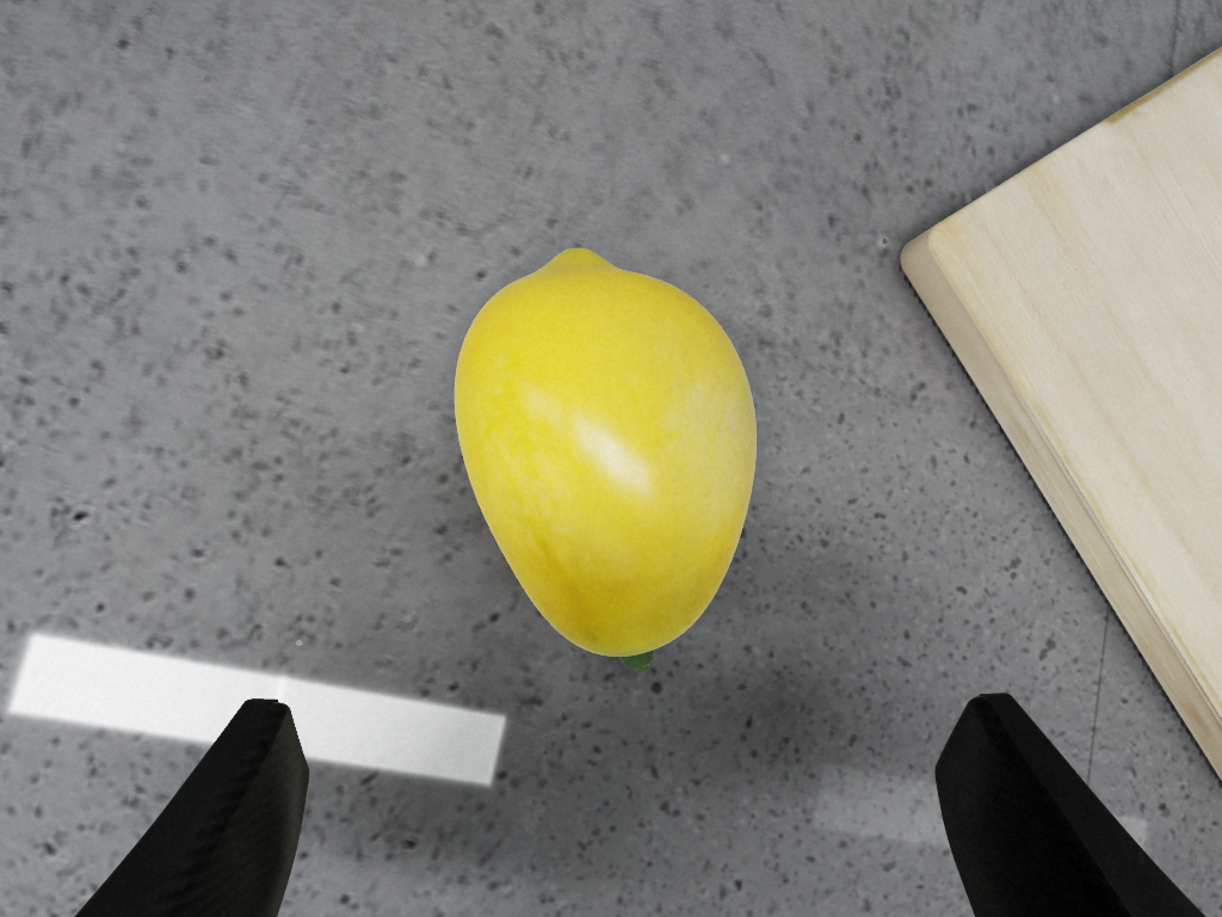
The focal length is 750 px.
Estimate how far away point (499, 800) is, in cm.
18.6
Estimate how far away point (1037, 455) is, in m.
0.217
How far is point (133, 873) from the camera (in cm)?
8.2
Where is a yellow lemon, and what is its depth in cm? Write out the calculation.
Position in the image: (646, 412)
Opposite edges: (514, 281), (710, 601)
Apparent size = sqrt((710 - 514)**2 + (601 - 281)**2) = 375 px
Real size ~ 7.5 cm
Depth = focal length * real size / apparent size = 750 * 7.5 / 375 = 15.0 cm
